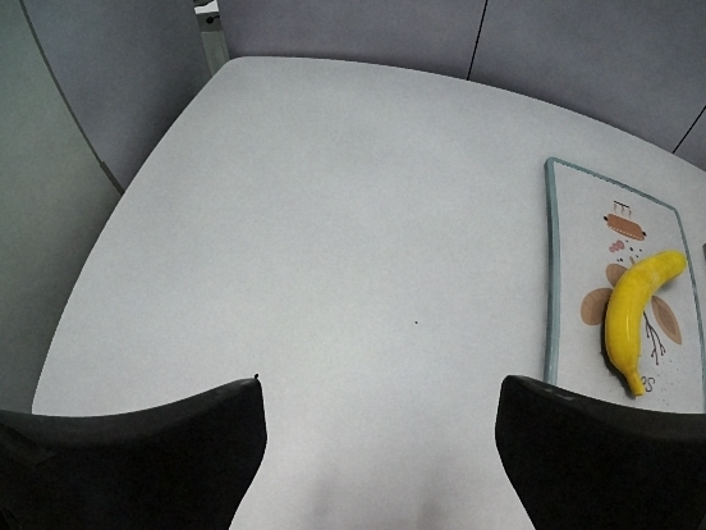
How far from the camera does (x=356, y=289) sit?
30.0 centimetres

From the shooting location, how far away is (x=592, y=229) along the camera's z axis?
0.32m

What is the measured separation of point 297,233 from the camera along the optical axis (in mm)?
328

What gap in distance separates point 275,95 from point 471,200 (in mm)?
294

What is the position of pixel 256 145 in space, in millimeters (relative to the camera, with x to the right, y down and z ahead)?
(-113, -139, 388)

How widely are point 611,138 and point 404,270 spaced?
41.3 centimetres

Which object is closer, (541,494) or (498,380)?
(541,494)

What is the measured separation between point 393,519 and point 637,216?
0.42 meters

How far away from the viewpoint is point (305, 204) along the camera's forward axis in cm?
34.4

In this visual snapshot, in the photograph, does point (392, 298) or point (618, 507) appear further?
point (392, 298)

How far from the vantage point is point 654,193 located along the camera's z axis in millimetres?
364

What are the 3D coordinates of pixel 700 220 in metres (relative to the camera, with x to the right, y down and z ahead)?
(0.520, -0.075, 0.345)

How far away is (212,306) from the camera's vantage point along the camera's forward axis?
0.963 ft

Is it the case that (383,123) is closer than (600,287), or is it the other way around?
(600,287)

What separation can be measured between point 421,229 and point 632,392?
0.25 m

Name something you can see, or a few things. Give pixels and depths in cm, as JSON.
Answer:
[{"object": "yellow banana", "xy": [624, 314], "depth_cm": 23.7}]

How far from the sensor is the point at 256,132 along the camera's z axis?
0.40m

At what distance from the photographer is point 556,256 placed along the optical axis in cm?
30.1
